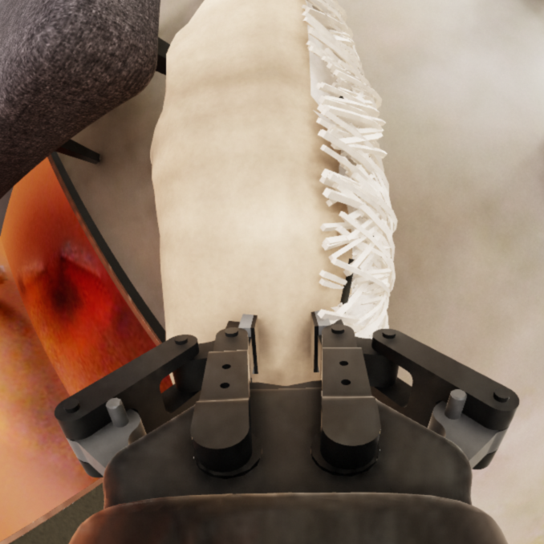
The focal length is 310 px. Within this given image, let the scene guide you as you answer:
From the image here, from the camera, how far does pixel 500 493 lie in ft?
1.353

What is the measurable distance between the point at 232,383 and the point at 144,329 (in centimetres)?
66.1

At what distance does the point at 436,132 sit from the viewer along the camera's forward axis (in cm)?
43.1

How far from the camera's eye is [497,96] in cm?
37.3

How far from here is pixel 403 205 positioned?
1.538 ft

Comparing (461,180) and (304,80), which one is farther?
(461,180)

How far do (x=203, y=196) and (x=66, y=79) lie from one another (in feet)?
0.739

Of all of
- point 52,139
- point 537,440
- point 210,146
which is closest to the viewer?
point 210,146

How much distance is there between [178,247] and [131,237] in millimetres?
652

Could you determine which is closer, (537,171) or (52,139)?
(52,139)

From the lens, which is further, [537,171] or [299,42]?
[537,171]

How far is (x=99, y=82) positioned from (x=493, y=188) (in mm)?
562

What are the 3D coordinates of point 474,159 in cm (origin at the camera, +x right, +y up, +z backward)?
(33.6, 19.0, -41.0)

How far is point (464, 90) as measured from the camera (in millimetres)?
397

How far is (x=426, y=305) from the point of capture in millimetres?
469

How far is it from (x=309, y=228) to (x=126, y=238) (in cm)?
71.7

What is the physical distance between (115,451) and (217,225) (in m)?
0.095

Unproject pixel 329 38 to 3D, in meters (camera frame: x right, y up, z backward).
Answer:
(0.030, 0.126, -0.130)

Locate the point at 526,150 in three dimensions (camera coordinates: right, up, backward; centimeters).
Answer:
(43.2, 21.0, -36.7)

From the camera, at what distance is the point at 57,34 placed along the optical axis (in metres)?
0.157

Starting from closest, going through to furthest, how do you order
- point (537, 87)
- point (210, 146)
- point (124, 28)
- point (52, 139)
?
point (210, 146), point (124, 28), point (52, 139), point (537, 87)

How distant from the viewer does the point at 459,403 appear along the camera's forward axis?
6.6 centimetres

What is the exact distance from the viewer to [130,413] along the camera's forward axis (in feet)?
0.256
